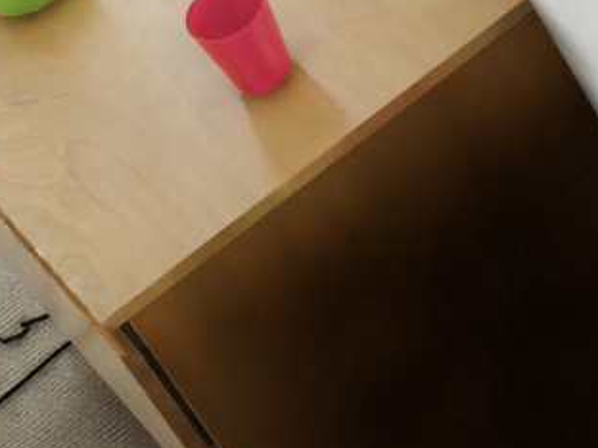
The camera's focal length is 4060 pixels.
(1) Tell me the distance from the camera to the point at (200, 316).
(A) 9.36m
(B) 3.58m
(C) 2.21m
(D) 5.79m
Solution: B
(2) Estimate the camera's range to the point at (330, 223).
(A) 7.30m
(B) 3.60m
Solution: B
(3) Can you measure the red cup near (227, 27) to the point at (223, 140)?
(A) 0.11m
(B) 0.02m
(C) 0.05m
(D) 0.01m
Solution: A
(4) Now find how far the point at (378, 393) is from the point at (200, 316).
(A) 0.24m
(B) 0.36m
Solution: A
(5) Please determine how far apart the point at (460, 8) and the point at (330, 223) are.
(A) 0.14m
(B) 0.22m
Solution: B
(6) What distance is there between the point at (384, 334) and the point at (138, 112)?
(A) 0.30m
(B) 1.37m
(C) 0.83m
(D) 0.50m
Solution: A
(7) Range to the point at (378, 393)?
(A) 0.44m
(B) 3.73m
(C) 1.83m
(D) 0.90m
Solution: B
